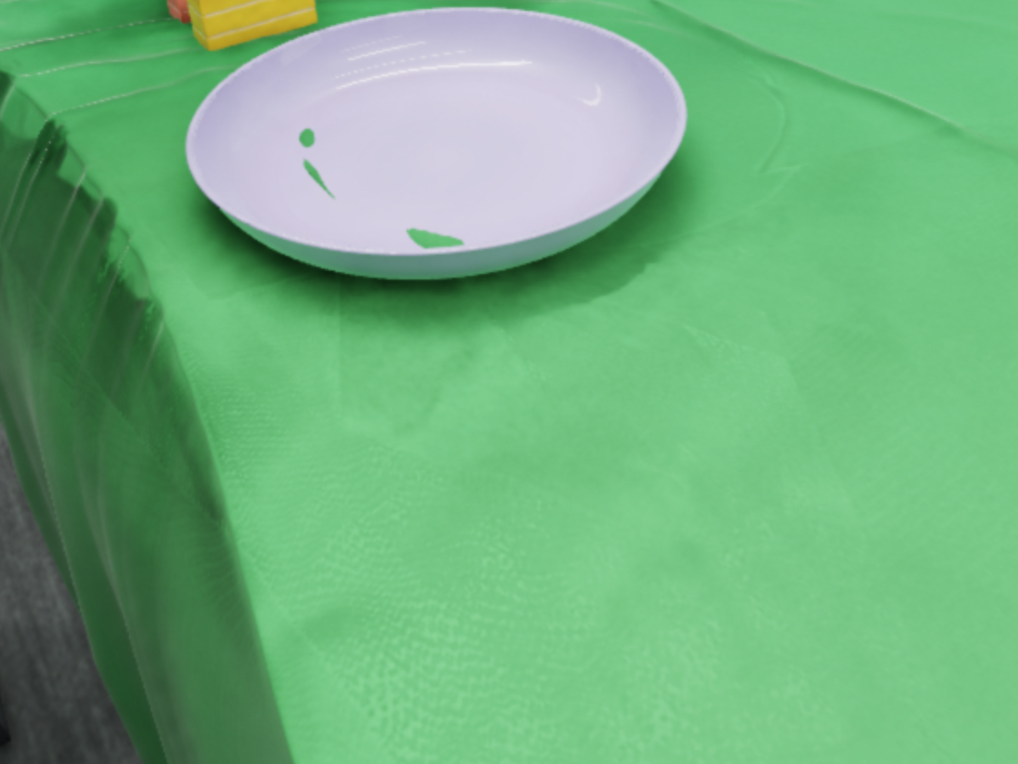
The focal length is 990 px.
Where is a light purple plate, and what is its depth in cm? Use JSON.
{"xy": [541, 91], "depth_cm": 45.5}
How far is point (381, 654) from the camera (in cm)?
23.6
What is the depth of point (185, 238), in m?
0.387
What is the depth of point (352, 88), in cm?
46.9
